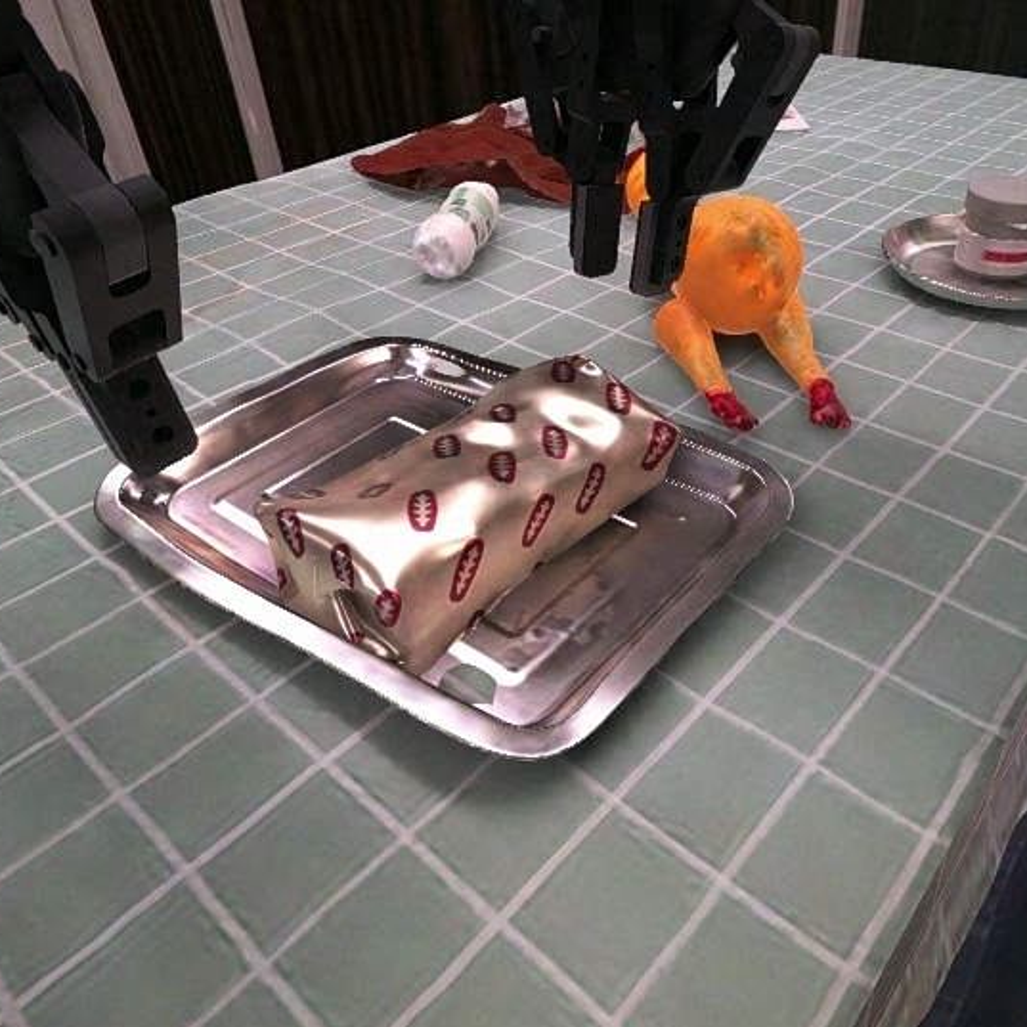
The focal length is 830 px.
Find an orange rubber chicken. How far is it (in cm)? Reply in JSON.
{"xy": [725, 249], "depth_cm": 42.1}
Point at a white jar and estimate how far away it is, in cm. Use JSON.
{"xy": [982, 257], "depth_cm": 50.8}
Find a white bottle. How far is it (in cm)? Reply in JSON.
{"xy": [463, 209], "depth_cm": 54.5}
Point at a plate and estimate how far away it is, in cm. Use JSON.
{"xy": [926, 262], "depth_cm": 53.9}
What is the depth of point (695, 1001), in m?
0.204
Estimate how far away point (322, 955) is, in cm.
21.5
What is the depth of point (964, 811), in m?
0.241
